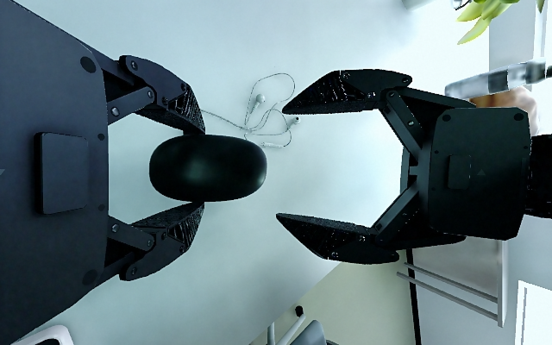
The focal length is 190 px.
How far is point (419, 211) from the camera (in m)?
0.14
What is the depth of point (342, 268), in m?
1.66
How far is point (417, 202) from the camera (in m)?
0.14
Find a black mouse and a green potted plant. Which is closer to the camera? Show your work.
Black mouse: at (238, 176), depth: about 17.1 cm
Green potted plant: at (493, 9), depth: about 48.1 cm
Depths: 17.1 < 48.1
Closer to the camera: black mouse
